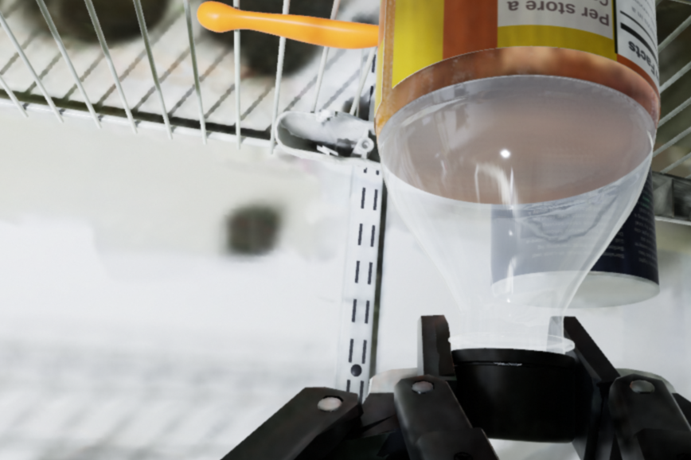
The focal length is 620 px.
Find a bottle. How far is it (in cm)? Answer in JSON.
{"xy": [561, 60], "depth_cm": 12.4}
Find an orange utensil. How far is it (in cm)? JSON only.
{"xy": [343, 31], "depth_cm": 31.6}
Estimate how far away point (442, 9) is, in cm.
13.2
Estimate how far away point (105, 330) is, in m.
0.453
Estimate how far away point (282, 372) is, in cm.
47.7
